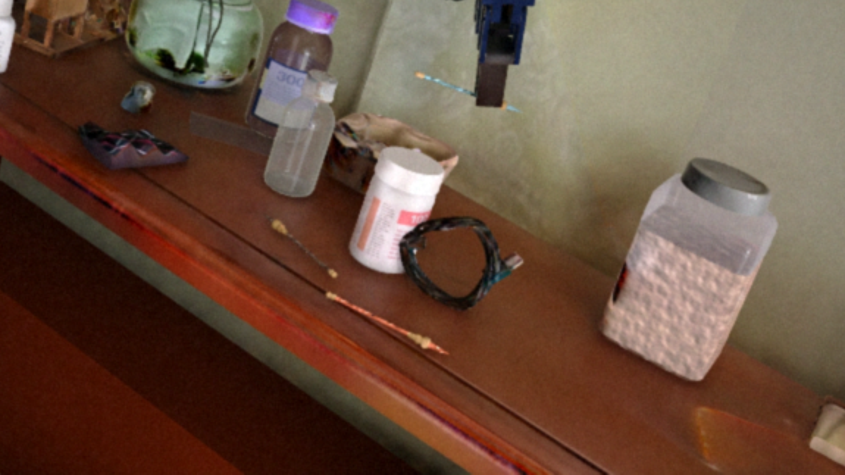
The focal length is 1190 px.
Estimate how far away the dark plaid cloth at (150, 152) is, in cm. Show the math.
Actual size ≈ 9.0 cm
Endpoints: (82, 142), (188, 159)
Size in pixels = √((188 - 82)² + (159 - 142)²) = 107 px
Distance from the camera = focal length · actual size / size in pixels = 1190 · 9.0 / 107 = 100.1 cm
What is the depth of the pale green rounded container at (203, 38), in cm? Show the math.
Actual size ≈ 13.4 cm
Endpoints: (128, 16), (258, 55)
Size in pixels = √((258 - 128)² + (55 - 16)²) = 136 px
Distance from the camera = focal length · actual size / size in pixels = 1190 · 13.4 / 136 = 117.2 cm
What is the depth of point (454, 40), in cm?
120.3
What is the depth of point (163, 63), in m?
1.169
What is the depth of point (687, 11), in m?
1.080
